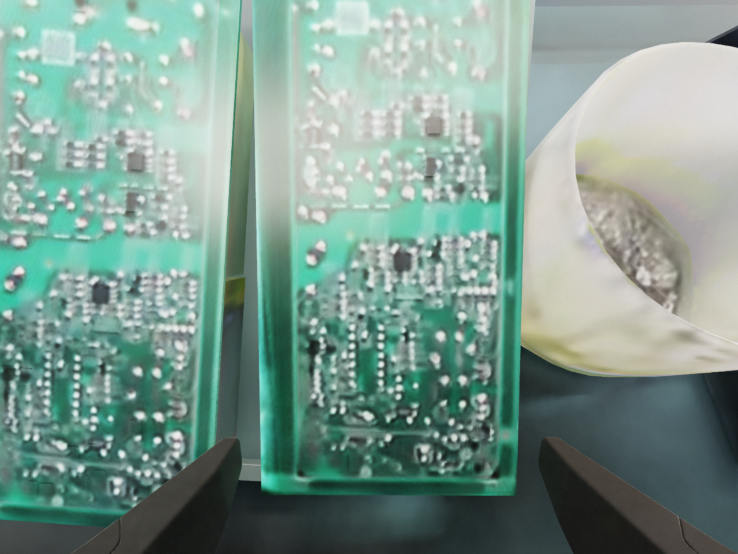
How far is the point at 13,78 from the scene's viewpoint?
118mm

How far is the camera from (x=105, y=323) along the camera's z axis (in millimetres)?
122

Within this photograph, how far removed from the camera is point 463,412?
125 millimetres

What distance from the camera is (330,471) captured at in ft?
0.412

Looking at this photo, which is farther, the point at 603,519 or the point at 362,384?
the point at 362,384

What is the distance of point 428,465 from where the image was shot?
12.6cm

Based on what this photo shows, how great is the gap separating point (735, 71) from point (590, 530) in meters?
0.143

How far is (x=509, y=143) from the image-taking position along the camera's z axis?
120mm

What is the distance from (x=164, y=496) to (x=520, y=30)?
15.6 centimetres

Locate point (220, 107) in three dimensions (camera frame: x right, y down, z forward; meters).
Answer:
(-0.045, -0.052, 0.119)

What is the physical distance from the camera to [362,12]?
0.117 meters

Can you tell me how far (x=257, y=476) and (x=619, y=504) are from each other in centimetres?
11.9

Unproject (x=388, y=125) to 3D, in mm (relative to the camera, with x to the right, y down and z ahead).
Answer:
(6, -47, 120)

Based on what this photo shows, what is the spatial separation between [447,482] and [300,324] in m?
0.070

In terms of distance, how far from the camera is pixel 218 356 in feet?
0.404

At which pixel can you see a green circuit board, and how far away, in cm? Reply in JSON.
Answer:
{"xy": [355, 119], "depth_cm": 11.9}

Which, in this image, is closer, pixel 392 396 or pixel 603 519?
pixel 603 519
